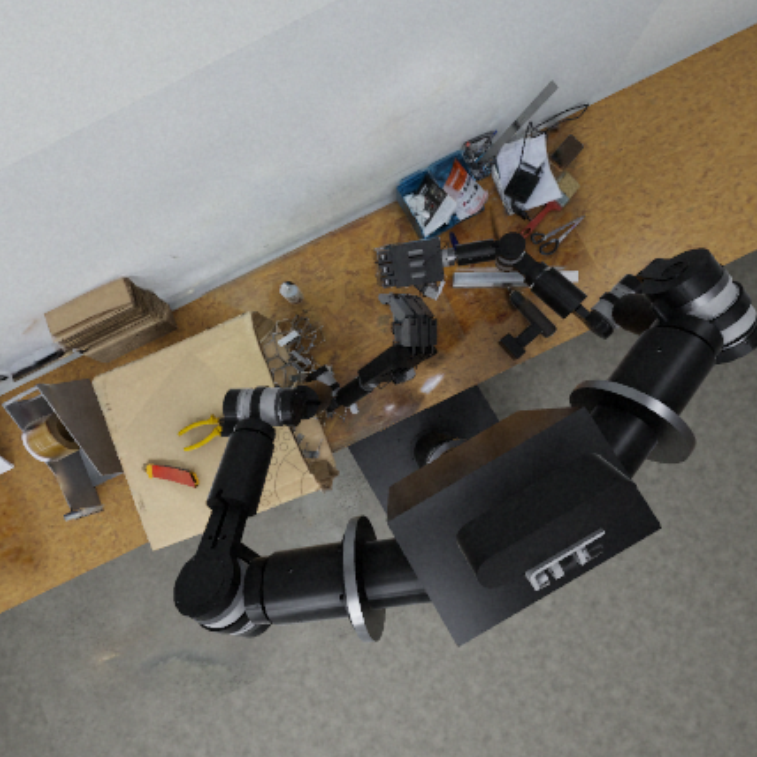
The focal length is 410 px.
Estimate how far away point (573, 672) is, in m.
1.896
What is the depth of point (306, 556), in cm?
59.5
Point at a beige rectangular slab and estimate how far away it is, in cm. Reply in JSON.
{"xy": [167, 407], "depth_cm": 99.0}
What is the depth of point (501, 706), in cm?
190.3
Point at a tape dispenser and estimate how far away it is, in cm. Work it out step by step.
Pixel: (82, 466)
Endpoints: (41, 384), (96, 486)
Span in pixels = √((96 − 41)² + (486 − 384)²) = 116 px
Actual span ≈ 35.5 cm
Depth = focal length × actual span / span in pixels = 410 × 35.5 / 116 = 125.5 cm
